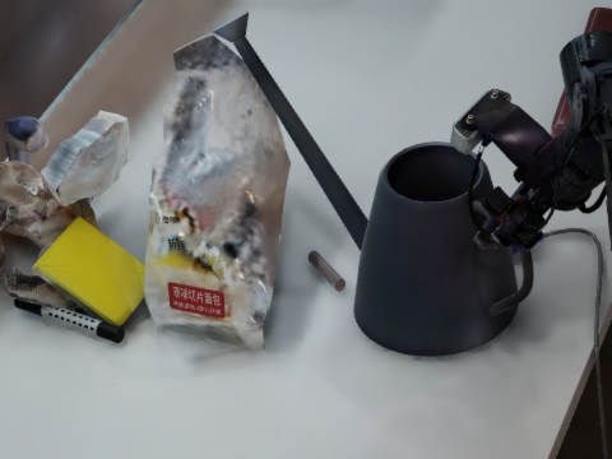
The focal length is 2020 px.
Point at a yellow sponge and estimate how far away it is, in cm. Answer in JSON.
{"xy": [78, 262], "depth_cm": 204.0}
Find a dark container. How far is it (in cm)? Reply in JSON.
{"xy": [416, 279], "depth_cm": 192.1}
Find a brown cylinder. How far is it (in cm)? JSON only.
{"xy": [332, 277], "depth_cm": 205.1}
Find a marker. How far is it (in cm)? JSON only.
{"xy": [54, 314], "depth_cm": 205.2}
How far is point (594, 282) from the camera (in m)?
2.02
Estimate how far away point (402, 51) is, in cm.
240.6
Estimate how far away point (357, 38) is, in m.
2.44
